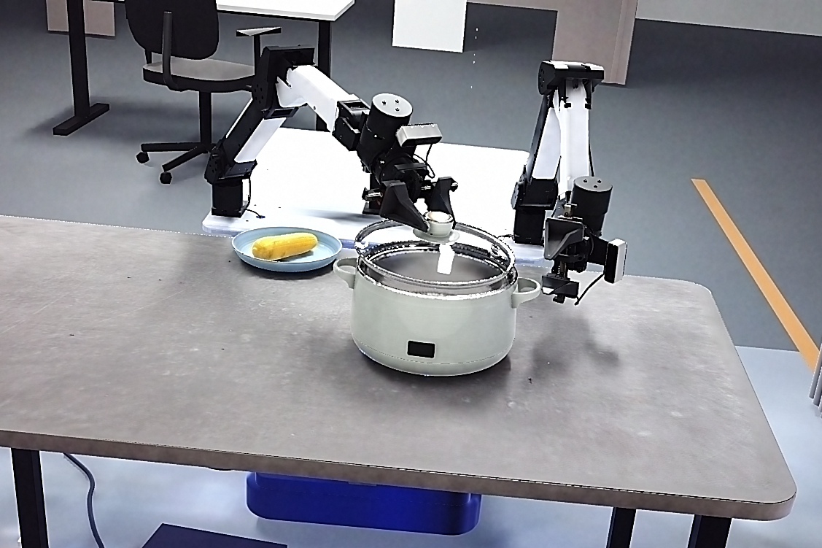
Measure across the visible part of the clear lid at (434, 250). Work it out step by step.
Real span ~ 23.5 cm
Opposite edges: (355, 250), (511, 250)
Span in the image = 511 - 355 = 156 px
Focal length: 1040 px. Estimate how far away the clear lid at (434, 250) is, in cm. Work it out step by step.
Depth = focal length * real span / span in the image = 1040 * 23.5 / 156 = 156.7 cm
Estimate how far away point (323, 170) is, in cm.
236.9
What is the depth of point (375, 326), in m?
1.473
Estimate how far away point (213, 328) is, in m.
1.590
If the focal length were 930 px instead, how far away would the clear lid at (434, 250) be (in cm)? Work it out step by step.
Depth = focal length * real span / span in the image = 930 * 23.5 / 156 = 140.1 cm
